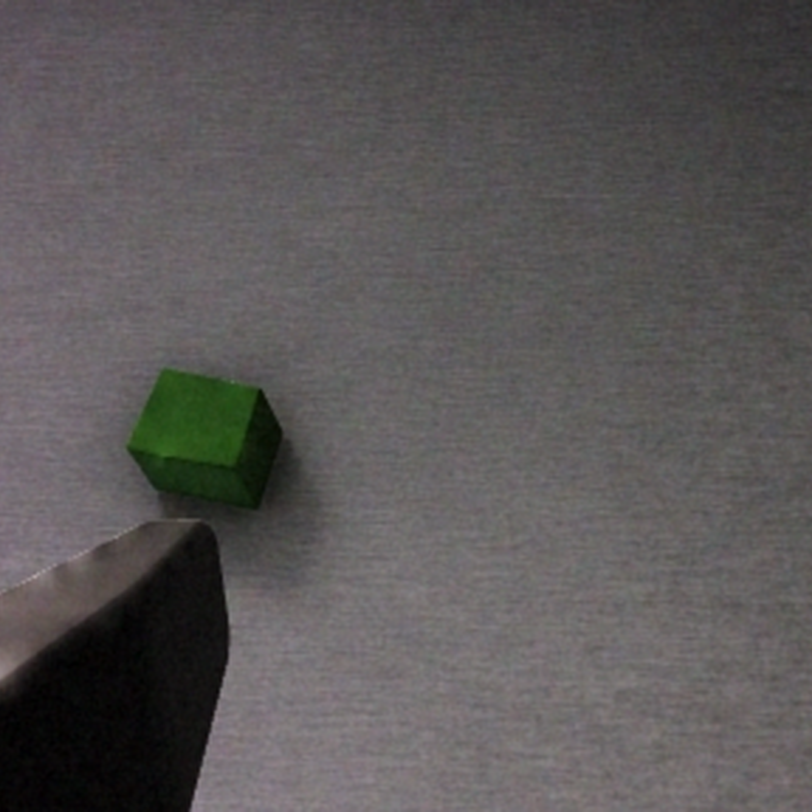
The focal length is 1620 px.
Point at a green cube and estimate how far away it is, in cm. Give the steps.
Pixel: (201, 444)
Edges: (135, 423), (276, 453)
Apparent size = √((276 − 135)² + (453 − 423)²) = 144 px
Physical size ≈ 3.8 cm
Distance from the camera = focal length × physical size ÷ apparent size = 1620 × 3.8 ÷ 144 = 42.8 cm
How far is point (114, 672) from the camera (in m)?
0.09
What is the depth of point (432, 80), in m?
0.51
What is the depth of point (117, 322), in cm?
47.2
